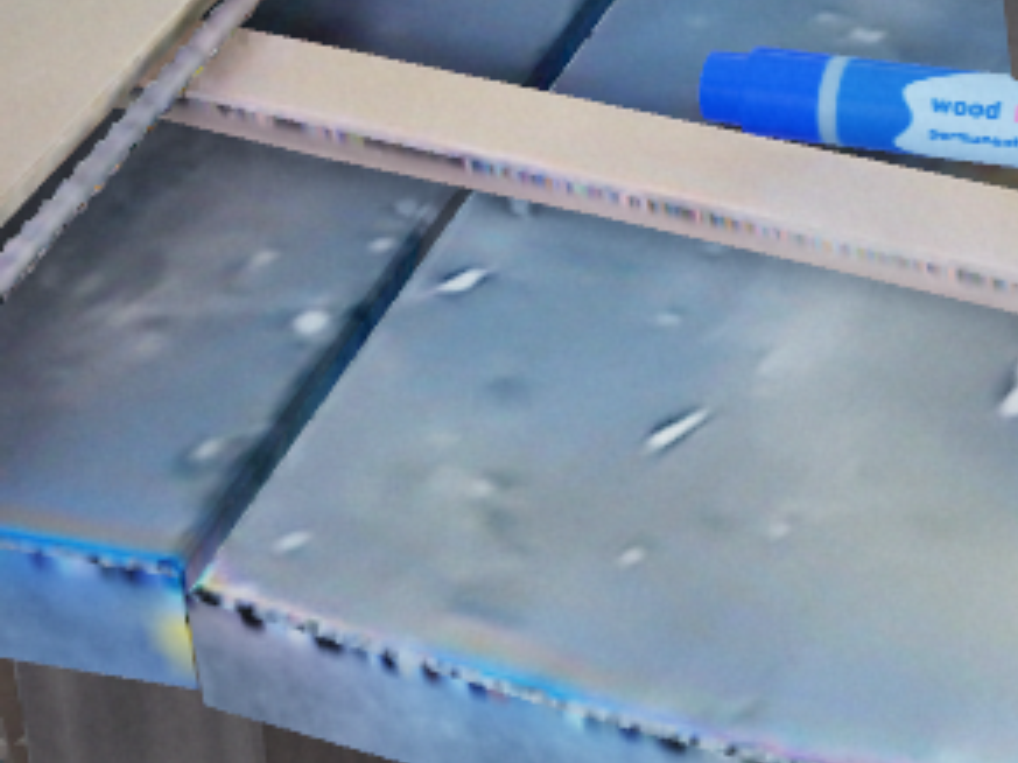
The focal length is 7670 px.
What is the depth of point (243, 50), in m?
1.66
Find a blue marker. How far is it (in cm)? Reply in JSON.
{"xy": [904, 96], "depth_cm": 161.9}
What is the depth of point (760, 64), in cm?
162.8
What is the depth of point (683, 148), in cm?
162.2
